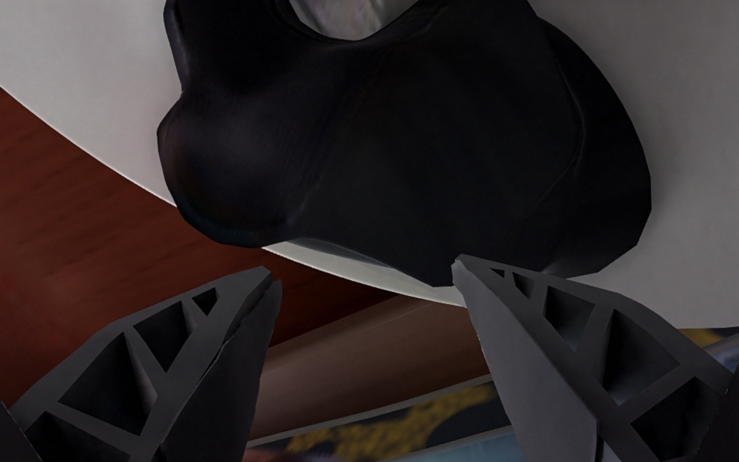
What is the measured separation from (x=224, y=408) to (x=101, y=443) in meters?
0.019

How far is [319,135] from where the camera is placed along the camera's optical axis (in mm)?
193

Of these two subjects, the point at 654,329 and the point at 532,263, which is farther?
the point at 532,263

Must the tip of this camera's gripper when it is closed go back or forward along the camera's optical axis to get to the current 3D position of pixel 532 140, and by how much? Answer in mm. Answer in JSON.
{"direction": "forward", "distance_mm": 57}

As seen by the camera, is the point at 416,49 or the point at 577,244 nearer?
the point at 416,49

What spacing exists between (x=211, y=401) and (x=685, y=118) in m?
0.208

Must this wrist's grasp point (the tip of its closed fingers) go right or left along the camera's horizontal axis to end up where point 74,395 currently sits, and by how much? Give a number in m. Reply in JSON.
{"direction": "left", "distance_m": 0.039}

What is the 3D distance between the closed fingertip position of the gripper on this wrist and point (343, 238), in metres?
0.082

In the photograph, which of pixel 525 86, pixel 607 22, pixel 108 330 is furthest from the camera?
pixel 607 22

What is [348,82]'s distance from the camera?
0.187m

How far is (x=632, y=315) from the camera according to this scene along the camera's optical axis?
0.283 ft

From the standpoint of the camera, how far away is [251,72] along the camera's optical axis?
0.689 ft

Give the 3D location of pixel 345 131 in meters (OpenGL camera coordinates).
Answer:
(-0.008, 0.034, -0.191)

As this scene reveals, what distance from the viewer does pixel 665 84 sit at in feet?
0.690

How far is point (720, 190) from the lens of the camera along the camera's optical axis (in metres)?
0.225

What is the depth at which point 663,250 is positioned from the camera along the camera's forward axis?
24.2 centimetres

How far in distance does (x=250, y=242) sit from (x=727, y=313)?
210mm

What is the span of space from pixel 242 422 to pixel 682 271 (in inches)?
8.63

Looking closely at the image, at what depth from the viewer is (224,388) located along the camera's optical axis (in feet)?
0.270

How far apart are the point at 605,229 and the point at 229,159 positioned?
0.491 ft

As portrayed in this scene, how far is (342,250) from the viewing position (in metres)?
0.242

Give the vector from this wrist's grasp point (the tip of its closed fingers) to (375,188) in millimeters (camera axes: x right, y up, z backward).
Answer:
(3, 26, -69)

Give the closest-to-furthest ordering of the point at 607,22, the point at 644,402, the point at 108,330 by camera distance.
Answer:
the point at 644,402 → the point at 108,330 → the point at 607,22

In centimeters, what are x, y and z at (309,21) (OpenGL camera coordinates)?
(-2.4, 8.2, -22.2)

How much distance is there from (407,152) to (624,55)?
0.091m

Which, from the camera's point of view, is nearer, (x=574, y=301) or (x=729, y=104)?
(x=574, y=301)

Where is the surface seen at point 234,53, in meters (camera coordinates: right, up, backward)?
(-0.051, 0.067, -0.213)
